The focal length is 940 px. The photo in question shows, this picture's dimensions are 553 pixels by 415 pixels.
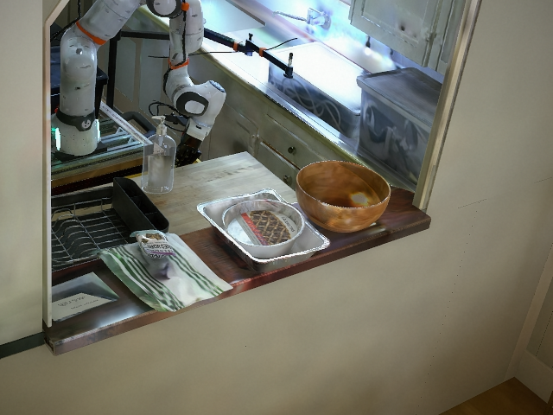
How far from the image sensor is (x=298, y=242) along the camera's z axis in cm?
261.1

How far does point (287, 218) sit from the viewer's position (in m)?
2.646

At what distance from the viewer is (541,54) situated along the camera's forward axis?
2.825 meters

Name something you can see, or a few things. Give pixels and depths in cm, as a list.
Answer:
- plate rack [81,200]: 278.2 cm
- kitchen drawer [298,150]: 373.3 cm
- cutlery holder [139,218]: 266.6 cm
- large wooden bowl [350,203]: 278.9 cm
- round pan [257,229]: 259.7 cm
- green striped white towel [154,287]: 234.1 cm

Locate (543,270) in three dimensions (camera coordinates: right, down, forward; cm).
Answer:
(101.9, 24.0, 357.7)

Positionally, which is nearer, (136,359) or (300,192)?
(136,359)

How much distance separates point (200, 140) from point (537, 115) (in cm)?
111.8

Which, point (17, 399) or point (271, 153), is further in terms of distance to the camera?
point (271, 153)

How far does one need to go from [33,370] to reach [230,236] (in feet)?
2.072

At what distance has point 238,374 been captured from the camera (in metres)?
2.724

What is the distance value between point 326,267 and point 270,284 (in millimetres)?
205

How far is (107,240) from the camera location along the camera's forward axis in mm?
2711

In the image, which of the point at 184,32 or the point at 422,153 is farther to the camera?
the point at 422,153

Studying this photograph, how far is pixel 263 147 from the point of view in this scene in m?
3.928

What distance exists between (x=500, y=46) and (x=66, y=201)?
1340mm

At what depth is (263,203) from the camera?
267.0 cm

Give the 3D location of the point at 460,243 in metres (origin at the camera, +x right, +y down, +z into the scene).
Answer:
(0.609, 0.119, 3.102)

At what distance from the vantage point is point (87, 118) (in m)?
3.025
